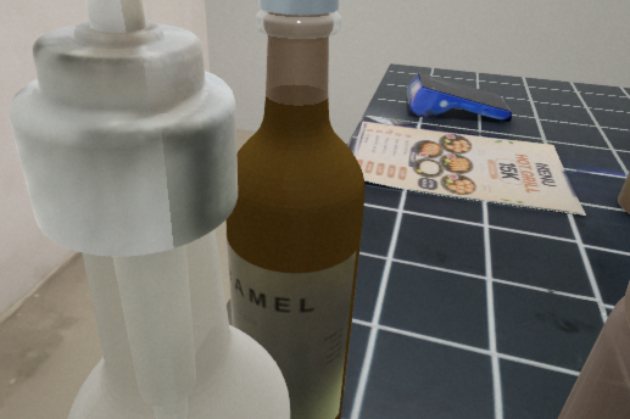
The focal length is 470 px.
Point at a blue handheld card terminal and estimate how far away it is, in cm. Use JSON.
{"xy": [427, 93], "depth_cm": 81.8}
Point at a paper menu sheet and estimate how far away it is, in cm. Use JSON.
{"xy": [389, 149], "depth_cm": 72.1}
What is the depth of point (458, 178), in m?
0.647
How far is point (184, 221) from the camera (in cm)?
9.4
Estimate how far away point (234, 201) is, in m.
0.109
